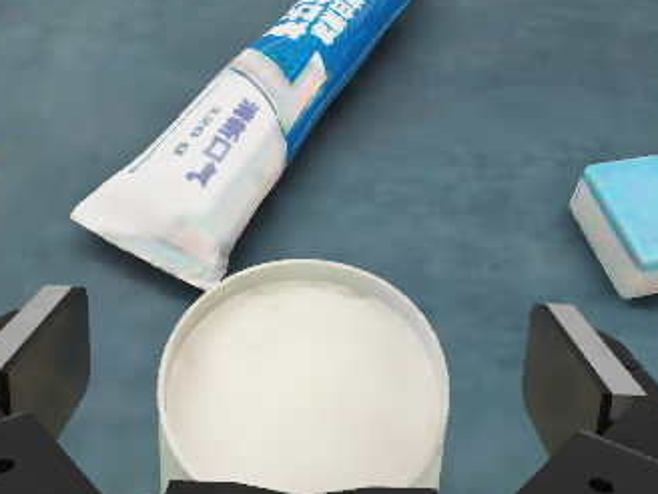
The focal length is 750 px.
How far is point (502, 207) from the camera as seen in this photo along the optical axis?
27.4cm

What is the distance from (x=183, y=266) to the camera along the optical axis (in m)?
0.239

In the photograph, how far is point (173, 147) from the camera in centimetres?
24.5

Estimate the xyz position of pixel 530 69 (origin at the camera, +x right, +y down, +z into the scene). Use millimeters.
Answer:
(88, -77, 323)

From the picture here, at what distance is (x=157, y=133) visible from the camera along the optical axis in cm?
28.9

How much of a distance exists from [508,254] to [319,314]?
12.6 centimetres

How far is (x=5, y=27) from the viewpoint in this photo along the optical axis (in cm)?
32.5

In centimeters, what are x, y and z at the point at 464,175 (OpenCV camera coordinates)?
(5.1, -2.7, 28.3)

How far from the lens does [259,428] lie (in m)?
0.139

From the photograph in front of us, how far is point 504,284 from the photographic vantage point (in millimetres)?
254

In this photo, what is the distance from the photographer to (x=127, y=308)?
242 mm

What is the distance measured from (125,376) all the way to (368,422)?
11.1 cm

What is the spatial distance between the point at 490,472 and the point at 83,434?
115 millimetres
